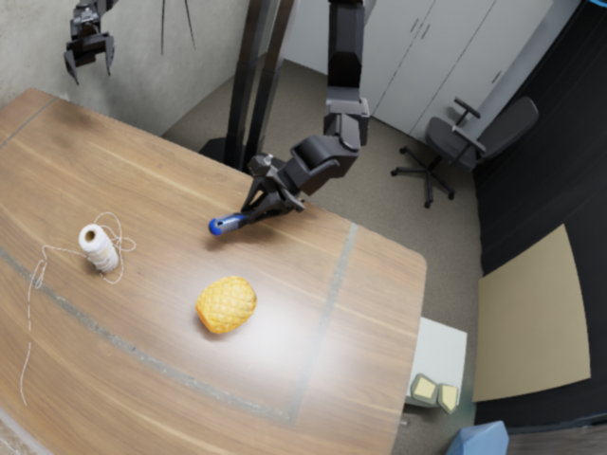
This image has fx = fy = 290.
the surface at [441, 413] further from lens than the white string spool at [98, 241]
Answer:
Yes.
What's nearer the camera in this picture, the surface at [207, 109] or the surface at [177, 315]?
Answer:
surface at [177, 315]
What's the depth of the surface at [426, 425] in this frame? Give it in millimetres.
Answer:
1246
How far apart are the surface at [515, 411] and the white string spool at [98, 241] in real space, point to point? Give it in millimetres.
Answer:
1896
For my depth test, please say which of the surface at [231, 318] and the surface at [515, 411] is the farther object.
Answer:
surface at [515, 411]
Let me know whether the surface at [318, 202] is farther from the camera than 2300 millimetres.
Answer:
No.
